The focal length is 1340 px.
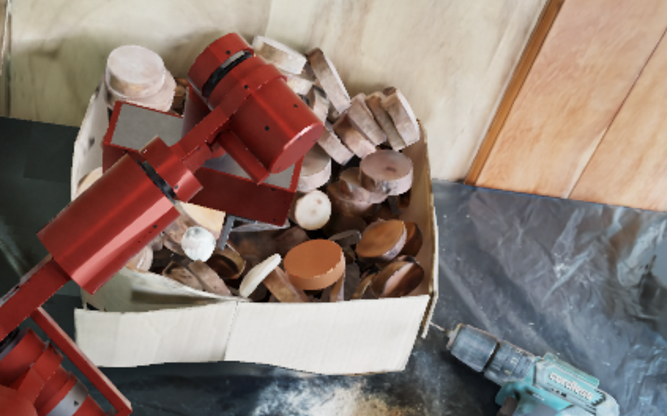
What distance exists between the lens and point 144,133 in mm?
1099

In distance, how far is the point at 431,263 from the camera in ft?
4.469

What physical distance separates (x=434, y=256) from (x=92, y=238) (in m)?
0.513

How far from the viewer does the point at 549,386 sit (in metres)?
1.417

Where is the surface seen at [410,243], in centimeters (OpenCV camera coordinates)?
(7.9, 3.7, 138.4)

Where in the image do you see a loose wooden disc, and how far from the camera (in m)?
(399, 112), 1.398 m

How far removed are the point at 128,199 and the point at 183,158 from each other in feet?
0.162

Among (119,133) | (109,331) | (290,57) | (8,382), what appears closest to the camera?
(8,382)

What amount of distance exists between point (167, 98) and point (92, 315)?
0.262 metres

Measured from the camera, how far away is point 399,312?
4.415ft

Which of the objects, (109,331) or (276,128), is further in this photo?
(109,331)

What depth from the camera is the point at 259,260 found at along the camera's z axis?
1408 mm

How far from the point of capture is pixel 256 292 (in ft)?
4.573

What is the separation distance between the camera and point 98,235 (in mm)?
935

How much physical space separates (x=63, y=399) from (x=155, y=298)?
0.381 meters

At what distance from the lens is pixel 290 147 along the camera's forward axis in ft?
3.116

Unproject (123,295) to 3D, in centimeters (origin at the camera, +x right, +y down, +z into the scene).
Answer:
(-21.2, 8.8, 134.1)

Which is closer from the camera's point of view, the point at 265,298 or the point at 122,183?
the point at 122,183
